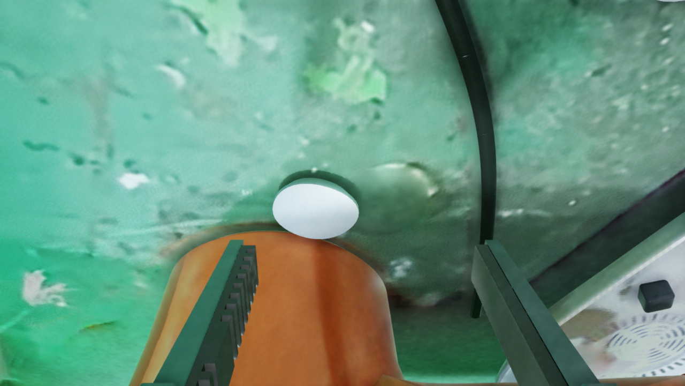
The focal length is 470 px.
Fingertips: closer than 3 centimeters to the black cord? Reply YES or NO.
Answer: NO.
In the left-right direction, how far is pixel (446, 76) from the fingers? Roughly is fine.
Answer: It comes to 3 centimeters to the right.
Please say distance from gripper finger tip until pixel (91, 314). Roughly is fine.
Answer: About 26 centimeters.
Pixel (396, 33) relative to the end effector axis, up/down, as seen from the wrist camera? Roughly is fine.
Answer: Around 6 centimeters up, I think.
Is it a move to the right to line the TCP up with pixel (396, 33)? Reply YES or NO.
Answer: YES.
Distance from the jaw tips to pixel (446, 76) along the approach axis? Roughly is fine.
Answer: Around 7 centimeters forward.
